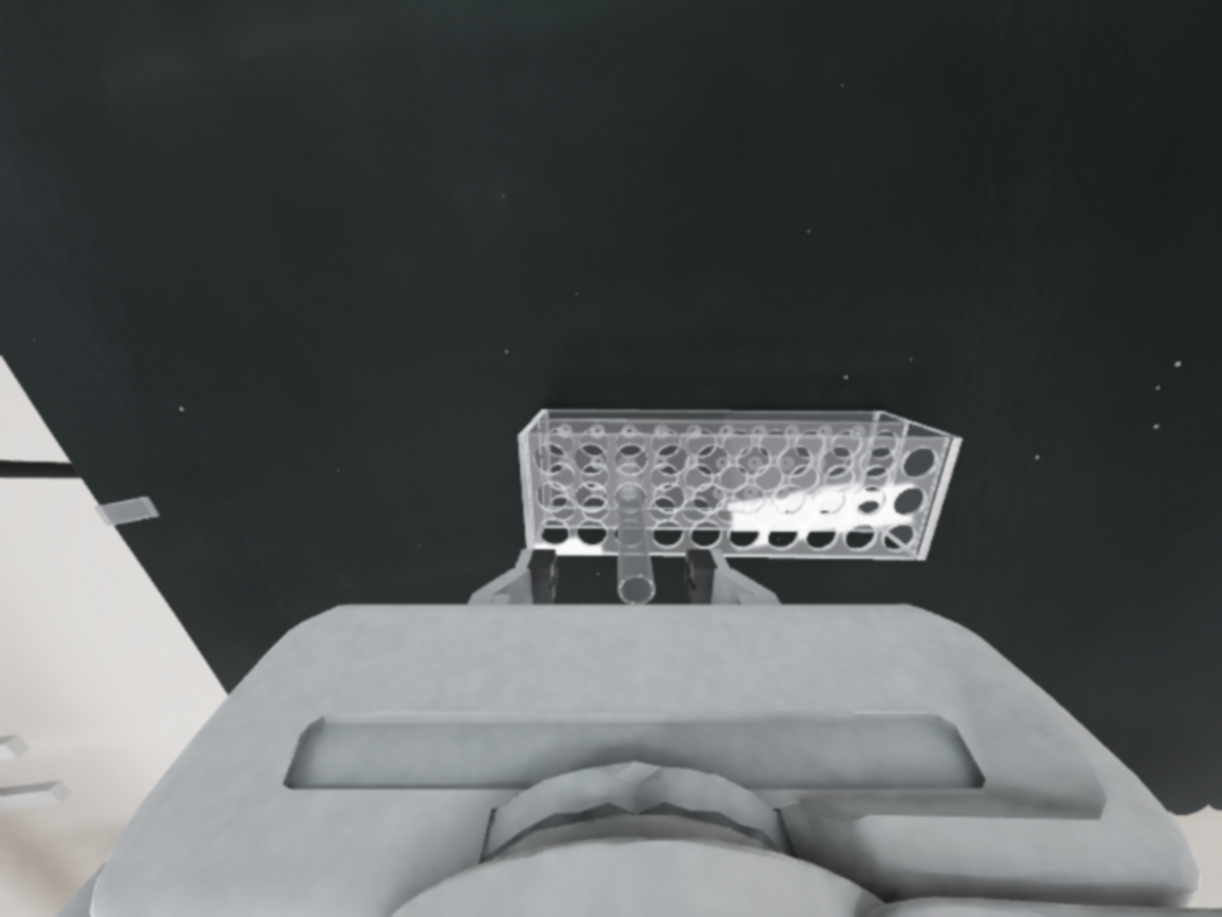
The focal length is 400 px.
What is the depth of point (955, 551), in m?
0.331
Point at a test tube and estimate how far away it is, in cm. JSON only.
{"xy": [632, 575], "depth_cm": 16.5}
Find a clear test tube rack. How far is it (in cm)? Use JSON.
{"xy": [745, 464], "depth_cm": 27.0}
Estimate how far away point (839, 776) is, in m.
0.081
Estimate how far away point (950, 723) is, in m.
0.089
